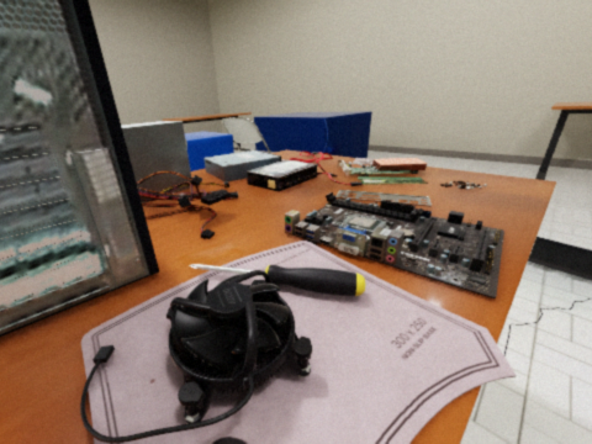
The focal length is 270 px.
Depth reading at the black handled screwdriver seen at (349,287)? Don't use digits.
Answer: twenty-six centimetres
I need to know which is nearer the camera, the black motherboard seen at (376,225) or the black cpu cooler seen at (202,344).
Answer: the black cpu cooler
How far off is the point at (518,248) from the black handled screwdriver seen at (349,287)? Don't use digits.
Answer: twenty-five centimetres
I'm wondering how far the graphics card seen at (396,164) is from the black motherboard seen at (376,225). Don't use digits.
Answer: thirty-three centimetres
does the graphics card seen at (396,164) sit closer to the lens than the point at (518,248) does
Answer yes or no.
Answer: no
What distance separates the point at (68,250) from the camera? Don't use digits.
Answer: twenty-two centimetres
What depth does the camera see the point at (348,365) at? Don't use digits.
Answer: twenty centimetres
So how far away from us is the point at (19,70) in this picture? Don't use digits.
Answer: seventeen centimetres
